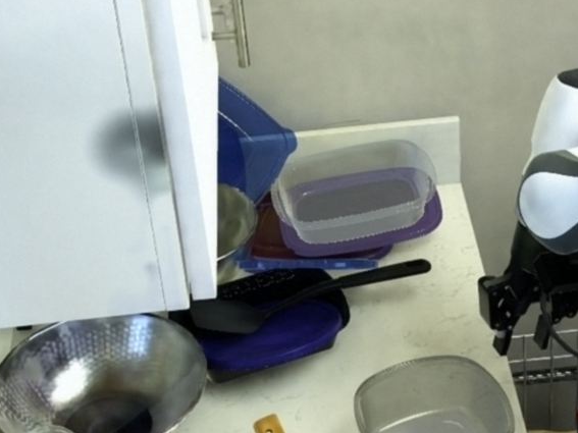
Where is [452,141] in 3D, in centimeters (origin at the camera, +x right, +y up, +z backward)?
(23.3, 10.8, -207.4)

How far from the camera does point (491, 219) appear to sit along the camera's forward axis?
217.6 cm

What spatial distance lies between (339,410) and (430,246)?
33.7 centimetres

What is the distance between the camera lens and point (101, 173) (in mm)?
1128

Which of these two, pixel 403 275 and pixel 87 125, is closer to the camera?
pixel 87 125

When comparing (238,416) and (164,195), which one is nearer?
(164,195)

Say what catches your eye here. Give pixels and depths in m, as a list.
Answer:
- cabinet door [190,100]: 1.134 m
- black utensil [245,321]: 1.851 m

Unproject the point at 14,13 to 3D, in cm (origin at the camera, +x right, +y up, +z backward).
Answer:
(-19.6, 14.5, -104.1)

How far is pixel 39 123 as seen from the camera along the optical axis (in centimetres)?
109.7

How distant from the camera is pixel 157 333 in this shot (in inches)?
71.22

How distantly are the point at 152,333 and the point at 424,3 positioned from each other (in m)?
0.575

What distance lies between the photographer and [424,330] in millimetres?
1868

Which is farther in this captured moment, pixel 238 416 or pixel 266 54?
pixel 266 54

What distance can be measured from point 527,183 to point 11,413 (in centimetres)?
70.2

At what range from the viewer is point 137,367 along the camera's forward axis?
1822mm

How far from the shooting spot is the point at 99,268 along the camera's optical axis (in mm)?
1183

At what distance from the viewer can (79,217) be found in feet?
3.778

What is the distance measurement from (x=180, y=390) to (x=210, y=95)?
51.8 centimetres
